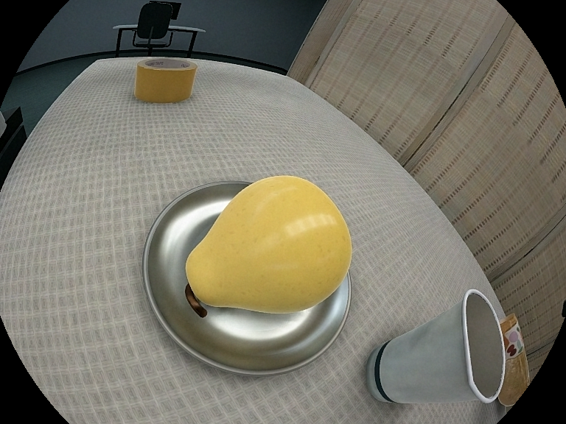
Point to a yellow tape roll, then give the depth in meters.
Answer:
[179, 76], 0.220 meters

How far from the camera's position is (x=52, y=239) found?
0.258ft

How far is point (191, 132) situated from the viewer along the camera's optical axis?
0.214m

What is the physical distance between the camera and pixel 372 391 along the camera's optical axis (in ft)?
0.314

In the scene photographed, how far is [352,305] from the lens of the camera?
0.147m

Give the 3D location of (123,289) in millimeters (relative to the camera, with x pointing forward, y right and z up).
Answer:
(91, -94, -46)

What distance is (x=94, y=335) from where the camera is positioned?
65mm

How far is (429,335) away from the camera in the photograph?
0.259 ft

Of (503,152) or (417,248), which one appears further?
(503,152)

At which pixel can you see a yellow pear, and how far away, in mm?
[262,266], 77 mm

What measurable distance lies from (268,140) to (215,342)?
238mm

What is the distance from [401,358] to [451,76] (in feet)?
2.211

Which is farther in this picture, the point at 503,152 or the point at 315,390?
the point at 503,152

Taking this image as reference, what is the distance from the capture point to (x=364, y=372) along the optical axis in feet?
0.359

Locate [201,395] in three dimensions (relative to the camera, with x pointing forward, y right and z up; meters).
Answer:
(0.072, -0.042, -0.096)

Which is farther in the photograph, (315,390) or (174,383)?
(315,390)

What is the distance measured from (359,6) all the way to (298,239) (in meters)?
0.879

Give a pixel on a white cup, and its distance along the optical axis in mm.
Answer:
(448,373), 52 mm

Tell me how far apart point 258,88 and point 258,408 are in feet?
1.744

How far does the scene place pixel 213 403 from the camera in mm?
71
